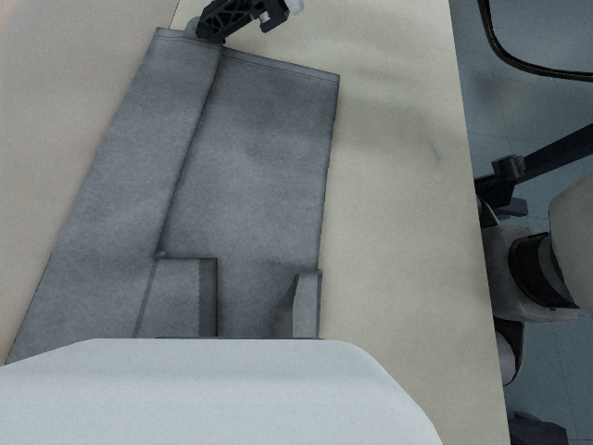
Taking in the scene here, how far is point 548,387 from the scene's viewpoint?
99.4 centimetres

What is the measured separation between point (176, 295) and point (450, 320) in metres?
0.262

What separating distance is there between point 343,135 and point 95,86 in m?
0.277

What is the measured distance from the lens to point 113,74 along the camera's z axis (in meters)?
0.249

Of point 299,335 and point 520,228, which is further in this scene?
point 520,228

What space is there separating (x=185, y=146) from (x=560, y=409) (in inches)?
67.44

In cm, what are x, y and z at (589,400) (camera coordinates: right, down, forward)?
(131.3, 79.4, 100.5)

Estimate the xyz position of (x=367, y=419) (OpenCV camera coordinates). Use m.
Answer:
(0.006, 0.016, 0.018)

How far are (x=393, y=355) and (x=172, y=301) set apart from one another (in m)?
0.203

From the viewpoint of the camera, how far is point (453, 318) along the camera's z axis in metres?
0.227

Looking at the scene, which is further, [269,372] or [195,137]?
[195,137]

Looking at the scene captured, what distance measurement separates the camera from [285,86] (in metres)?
0.272

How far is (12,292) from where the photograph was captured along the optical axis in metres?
0.182

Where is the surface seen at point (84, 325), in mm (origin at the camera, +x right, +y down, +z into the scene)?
(-165, 81, 175)

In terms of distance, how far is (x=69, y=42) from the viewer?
25.3 cm

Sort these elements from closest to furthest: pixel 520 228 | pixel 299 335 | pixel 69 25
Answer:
pixel 299 335
pixel 69 25
pixel 520 228

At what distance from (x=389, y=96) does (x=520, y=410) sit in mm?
1428

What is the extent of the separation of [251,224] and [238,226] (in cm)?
1.2

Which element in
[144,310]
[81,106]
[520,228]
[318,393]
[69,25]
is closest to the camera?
[318,393]

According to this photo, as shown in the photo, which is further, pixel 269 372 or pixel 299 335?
pixel 299 335

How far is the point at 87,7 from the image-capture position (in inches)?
10.59

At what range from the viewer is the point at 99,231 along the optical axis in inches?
7.68

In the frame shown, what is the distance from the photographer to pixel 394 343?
0.696 ft
